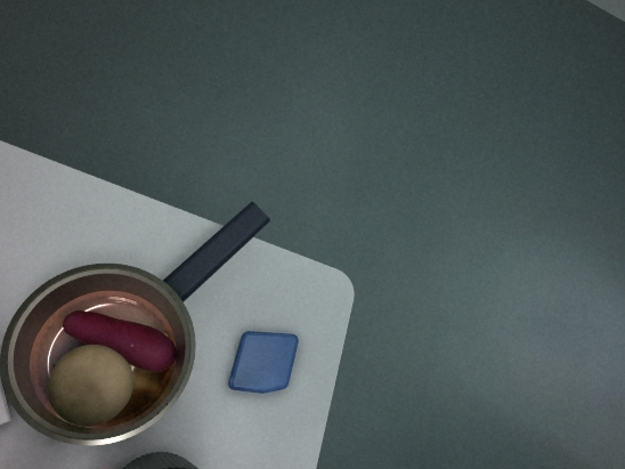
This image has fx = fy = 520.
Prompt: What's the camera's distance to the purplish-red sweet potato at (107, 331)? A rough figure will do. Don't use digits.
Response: fifty-four centimetres

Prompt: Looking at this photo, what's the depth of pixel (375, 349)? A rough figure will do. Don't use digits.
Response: one hundred forty-eight centimetres

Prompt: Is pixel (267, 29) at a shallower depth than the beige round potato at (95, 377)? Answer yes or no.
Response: no

